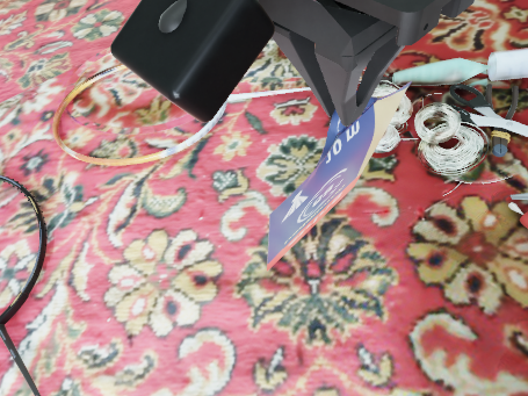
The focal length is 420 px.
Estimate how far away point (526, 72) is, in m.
0.46
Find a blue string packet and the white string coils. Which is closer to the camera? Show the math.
Blue string packet: pixel (316, 202), depth ~ 32.3 cm
White string coils: pixel (428, 144), depth ~ 44.0 cm
Compare the depths: 32.3 < 44.0
Closer: blue string packet
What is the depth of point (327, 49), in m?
0.18
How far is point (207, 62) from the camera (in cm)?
12.7
